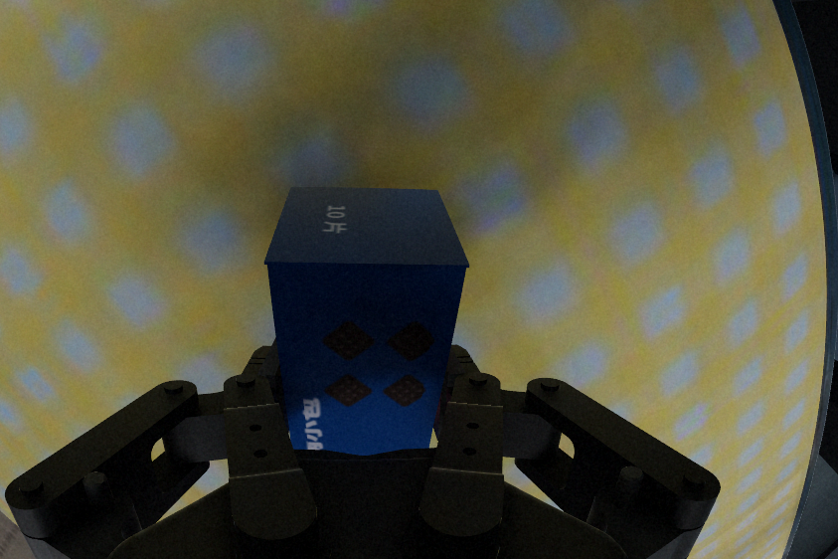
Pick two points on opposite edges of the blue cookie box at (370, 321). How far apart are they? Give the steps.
Physical size ≈ 4.4 cm
Endpoints: (273, 319), (455, 323)
Size in pixels = √((455 - 273)² + (323 - 319)²) = 182 px
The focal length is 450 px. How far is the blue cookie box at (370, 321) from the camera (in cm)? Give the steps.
Depth = focal length × physical size / size in pixels = 450 × 4.4 / 182 = 10.9 cm
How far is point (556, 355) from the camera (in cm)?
21.8
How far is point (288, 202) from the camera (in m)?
0.127
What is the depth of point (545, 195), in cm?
18.8
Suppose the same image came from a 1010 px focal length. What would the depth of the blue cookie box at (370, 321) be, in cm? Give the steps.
Depth = focal length × physical size / size in pixels = 1010 × 4.4 / 182 = 24.4 cm
